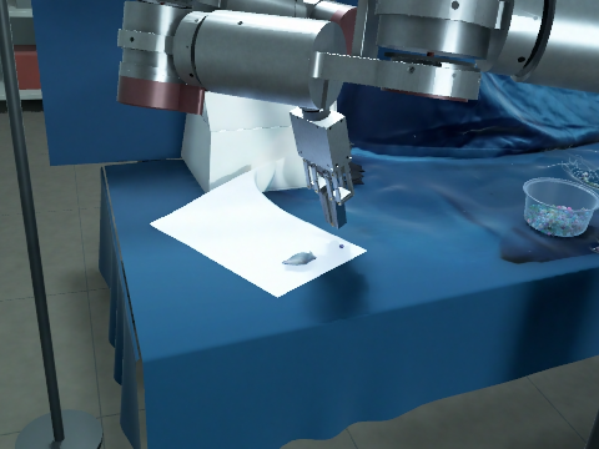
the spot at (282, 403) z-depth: 3 ft
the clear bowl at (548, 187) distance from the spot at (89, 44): 3 ft
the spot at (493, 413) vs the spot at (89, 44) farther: the spot at (493, 413)
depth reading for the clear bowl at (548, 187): 4 ft
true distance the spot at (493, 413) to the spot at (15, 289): 5 ft
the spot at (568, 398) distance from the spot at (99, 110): 5 ft
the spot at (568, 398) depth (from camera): 6 ft
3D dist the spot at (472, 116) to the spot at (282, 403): 3 ft
